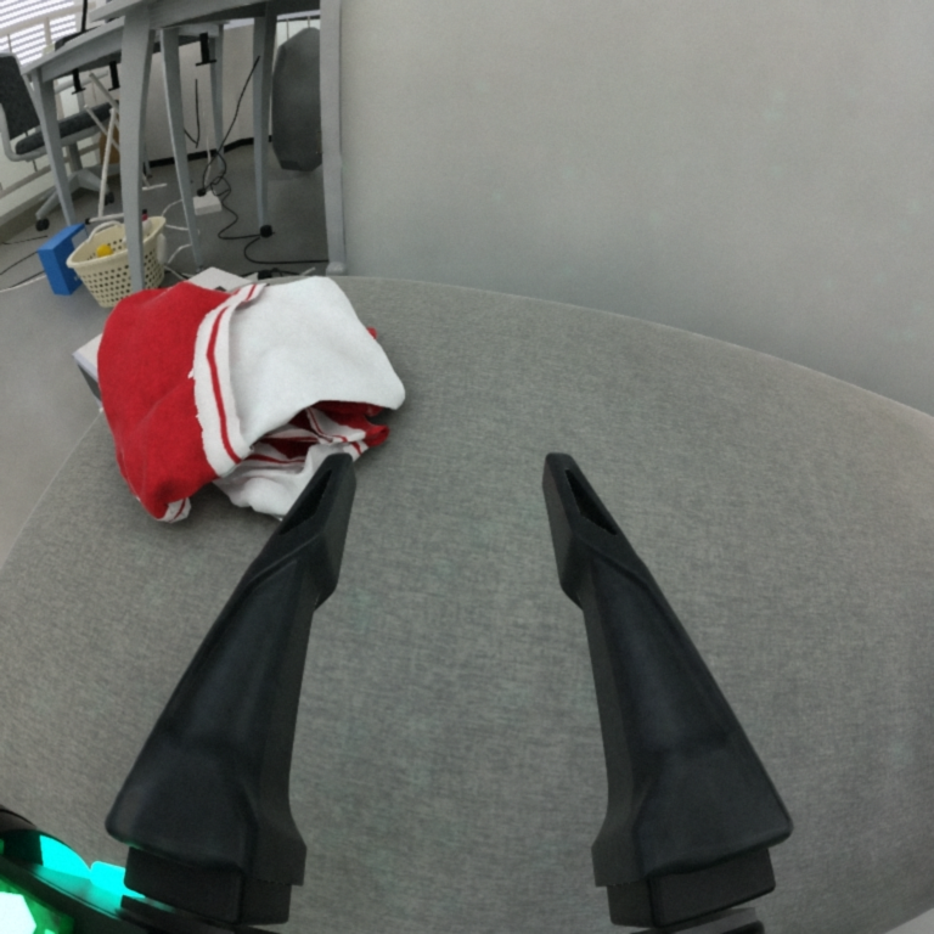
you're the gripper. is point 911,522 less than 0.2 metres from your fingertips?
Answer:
no
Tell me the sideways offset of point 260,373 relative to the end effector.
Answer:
left: 0.094 metres
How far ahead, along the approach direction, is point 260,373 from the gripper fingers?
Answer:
~0.118 metres
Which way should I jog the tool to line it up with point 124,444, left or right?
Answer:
left
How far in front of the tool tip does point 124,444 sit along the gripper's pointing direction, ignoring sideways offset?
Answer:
~0.086 metres
